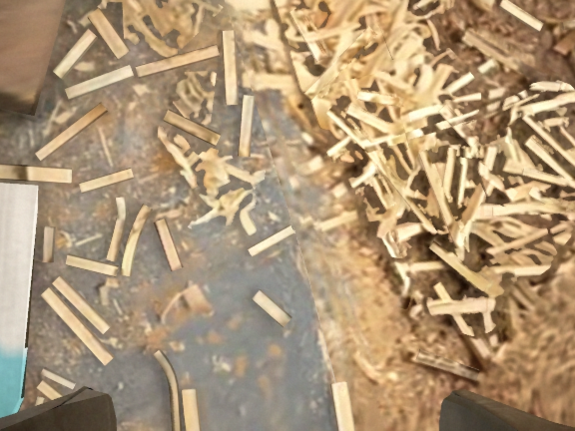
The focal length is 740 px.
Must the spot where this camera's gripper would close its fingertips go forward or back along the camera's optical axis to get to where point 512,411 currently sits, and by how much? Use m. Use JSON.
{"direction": "back", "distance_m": 0.027}

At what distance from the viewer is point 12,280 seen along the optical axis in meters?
0.383

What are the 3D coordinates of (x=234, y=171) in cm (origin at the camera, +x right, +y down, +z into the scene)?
(-2.7, -2.3, 38.0)

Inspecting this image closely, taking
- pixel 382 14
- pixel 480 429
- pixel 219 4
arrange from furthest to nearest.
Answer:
pixel 382 14 → pixel 219 4 → pixel 480 429

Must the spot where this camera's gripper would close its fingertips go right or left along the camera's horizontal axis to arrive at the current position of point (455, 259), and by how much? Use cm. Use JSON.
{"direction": "right", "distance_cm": 10.4}

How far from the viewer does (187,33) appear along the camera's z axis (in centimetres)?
37.6

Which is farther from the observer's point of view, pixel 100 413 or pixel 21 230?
pixel 21 230

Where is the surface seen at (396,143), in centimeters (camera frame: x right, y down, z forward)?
(6.3, -4.2, 42.7)

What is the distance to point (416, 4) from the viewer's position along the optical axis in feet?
1.416

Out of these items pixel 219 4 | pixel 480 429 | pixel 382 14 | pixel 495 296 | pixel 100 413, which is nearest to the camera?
pixel 480 429

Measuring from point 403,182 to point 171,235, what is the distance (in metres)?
0.138

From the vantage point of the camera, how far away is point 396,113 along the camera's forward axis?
42.7 cm

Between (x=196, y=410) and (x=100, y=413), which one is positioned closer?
(x=100, y=413)

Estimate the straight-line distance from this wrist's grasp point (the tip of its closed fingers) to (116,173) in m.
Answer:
0.263

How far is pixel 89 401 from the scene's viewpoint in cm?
12.9

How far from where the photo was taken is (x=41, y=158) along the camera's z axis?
15.12 inches

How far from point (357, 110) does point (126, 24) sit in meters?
0.132

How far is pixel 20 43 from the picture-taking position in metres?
0.343

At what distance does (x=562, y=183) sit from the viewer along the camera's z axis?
459 mm

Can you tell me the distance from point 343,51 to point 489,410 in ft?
1.056

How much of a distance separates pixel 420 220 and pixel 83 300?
0.194m

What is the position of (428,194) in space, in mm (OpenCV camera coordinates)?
(83, -13, 434)

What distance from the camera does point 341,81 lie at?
0.410m

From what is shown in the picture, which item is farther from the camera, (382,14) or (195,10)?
(382,14)

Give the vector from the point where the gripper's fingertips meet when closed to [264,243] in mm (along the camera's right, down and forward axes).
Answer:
(-9, -17, 242)

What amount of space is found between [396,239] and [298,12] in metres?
0.139

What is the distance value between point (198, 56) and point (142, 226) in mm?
92
